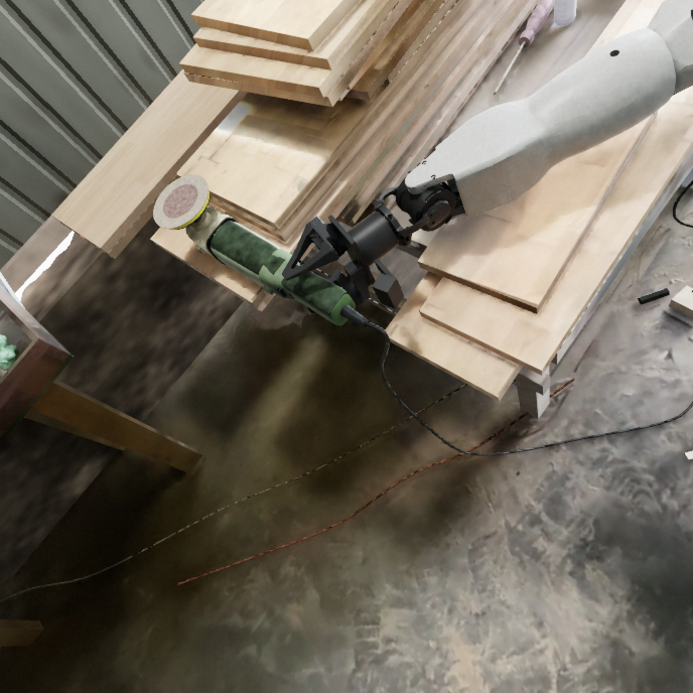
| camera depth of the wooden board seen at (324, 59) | 67.1 centimeters |
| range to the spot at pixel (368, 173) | 83.8 centimeters |
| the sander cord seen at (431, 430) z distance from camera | 105.3 centimeters |
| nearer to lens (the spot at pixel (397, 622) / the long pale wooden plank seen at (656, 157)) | the long pale wooden plank seen at (656, 157) |
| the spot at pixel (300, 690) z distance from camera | 134.9 centimeters |
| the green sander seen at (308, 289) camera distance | 66.5 centimeters |
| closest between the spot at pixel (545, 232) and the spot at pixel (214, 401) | the spot at pixel (545, 232) |
